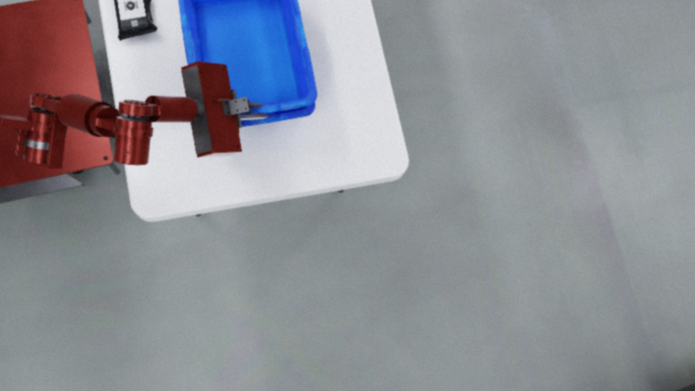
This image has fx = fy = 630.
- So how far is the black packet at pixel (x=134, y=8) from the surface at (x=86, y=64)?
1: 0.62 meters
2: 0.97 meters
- 1
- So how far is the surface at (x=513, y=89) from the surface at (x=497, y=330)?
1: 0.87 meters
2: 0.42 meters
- 1
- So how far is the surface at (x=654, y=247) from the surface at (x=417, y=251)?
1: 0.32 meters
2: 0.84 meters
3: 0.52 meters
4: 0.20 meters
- 2
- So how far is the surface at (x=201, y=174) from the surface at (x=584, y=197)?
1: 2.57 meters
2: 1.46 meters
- 2
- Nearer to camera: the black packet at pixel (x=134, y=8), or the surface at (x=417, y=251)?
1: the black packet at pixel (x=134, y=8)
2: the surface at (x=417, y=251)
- 1
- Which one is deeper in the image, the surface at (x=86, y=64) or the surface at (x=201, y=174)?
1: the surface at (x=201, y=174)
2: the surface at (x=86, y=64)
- 2
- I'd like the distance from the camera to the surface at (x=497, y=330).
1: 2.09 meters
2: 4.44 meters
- 1
